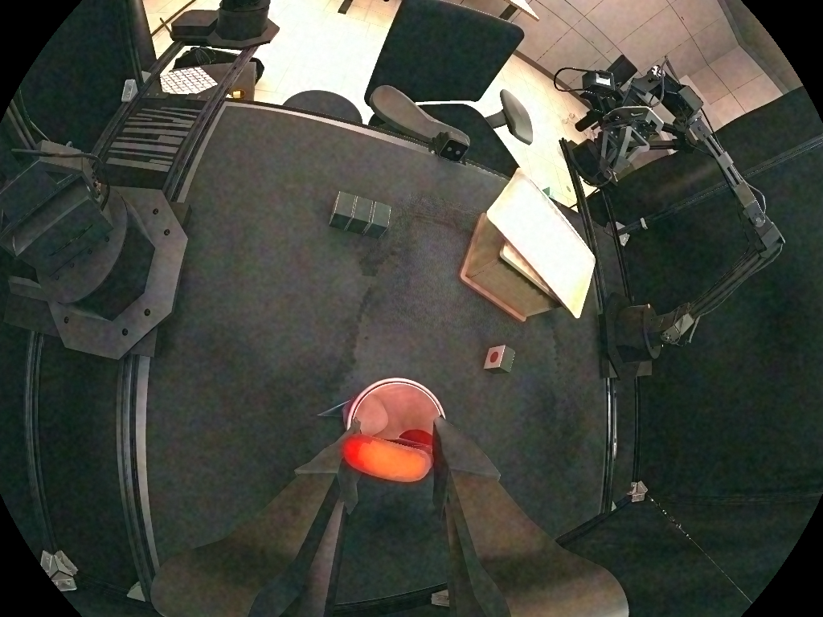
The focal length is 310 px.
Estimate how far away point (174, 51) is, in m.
0.318
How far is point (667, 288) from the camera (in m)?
0.637
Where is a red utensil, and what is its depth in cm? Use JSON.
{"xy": [414, 459], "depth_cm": 6.1}
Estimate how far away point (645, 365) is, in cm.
65.1
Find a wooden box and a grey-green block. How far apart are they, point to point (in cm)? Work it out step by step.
Wooden box: pixel (505, 268), depth ≈ 41.5 cm
Grey-green block: pixel (341, 222), depth ≈ 39.0 cm
Offset across the image ≈ 23.0 cm
Depth offset = 41.5 - 39.0 = 2.5 cm
Distance = √(offset across the image² + depth offset²) = √(23.0² + 2.5²) = 23.1 cm
